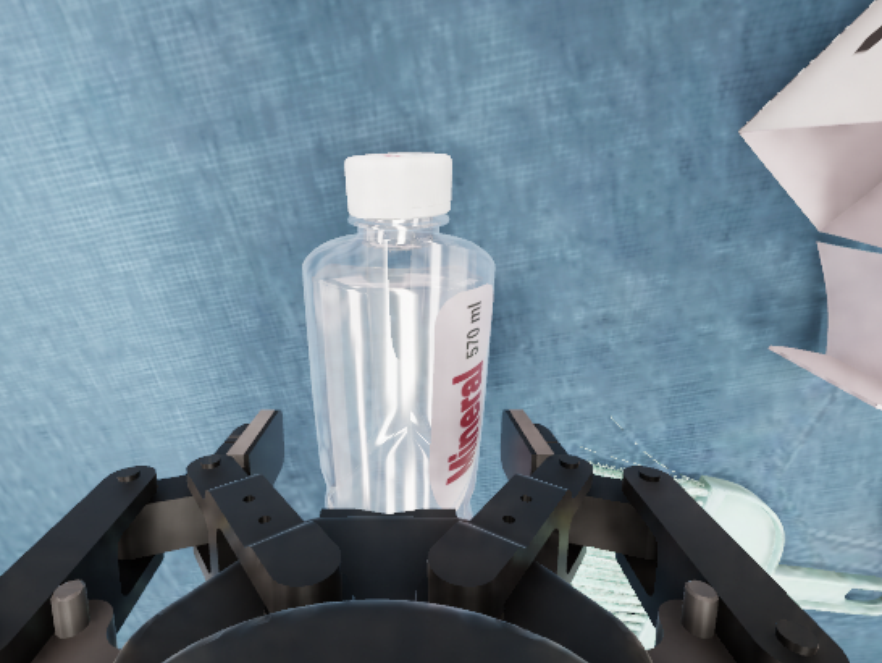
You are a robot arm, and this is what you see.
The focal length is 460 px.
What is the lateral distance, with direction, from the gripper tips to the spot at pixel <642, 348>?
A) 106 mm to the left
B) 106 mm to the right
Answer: B) 106 mm to the right
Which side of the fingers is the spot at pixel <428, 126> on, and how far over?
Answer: 13 mm to the right
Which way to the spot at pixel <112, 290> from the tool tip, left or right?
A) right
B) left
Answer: B) left
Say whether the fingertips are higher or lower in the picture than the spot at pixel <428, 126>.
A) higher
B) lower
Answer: B) lower
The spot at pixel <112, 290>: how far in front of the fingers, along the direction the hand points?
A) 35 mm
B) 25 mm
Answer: B) 25 mm
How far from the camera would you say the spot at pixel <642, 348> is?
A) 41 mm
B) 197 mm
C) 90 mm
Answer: B) 197 mm
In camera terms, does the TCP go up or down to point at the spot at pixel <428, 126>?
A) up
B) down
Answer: A) up
